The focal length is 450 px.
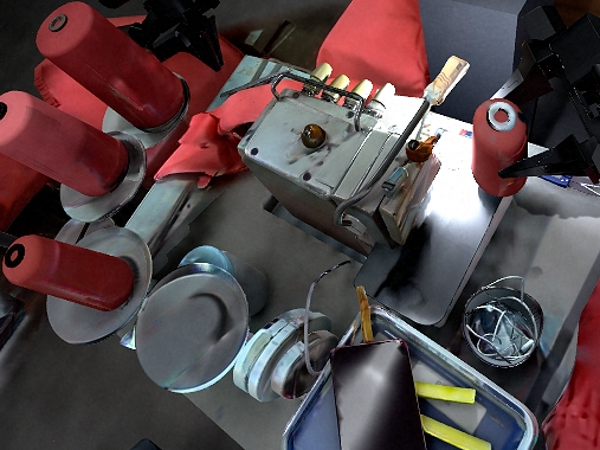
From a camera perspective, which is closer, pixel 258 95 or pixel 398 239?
pixel 398 239

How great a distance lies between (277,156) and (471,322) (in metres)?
0.298

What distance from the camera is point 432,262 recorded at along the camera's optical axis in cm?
49.5

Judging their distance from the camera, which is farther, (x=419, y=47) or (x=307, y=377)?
(x=419, y=47)

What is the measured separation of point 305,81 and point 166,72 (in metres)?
0.214

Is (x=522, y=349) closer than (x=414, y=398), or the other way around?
(x=414, y=398)

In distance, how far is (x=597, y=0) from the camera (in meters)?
0.942

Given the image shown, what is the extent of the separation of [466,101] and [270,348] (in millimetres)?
558

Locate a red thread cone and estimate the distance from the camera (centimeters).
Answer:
(497,153), 38.2 centimeters

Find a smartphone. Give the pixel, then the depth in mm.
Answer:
(373, 425), 418 mm

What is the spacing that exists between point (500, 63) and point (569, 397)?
0.444 meters

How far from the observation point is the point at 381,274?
51.0 cm

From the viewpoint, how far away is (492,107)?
15.18 inches

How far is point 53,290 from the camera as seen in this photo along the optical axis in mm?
480

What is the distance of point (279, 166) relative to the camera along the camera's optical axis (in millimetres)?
470

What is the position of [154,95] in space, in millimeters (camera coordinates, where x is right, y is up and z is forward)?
(-180, 161, 566)

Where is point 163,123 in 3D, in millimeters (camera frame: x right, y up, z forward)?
(-179, 134, 604)

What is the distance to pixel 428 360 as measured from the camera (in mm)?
441

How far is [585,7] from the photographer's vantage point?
0.946 metres
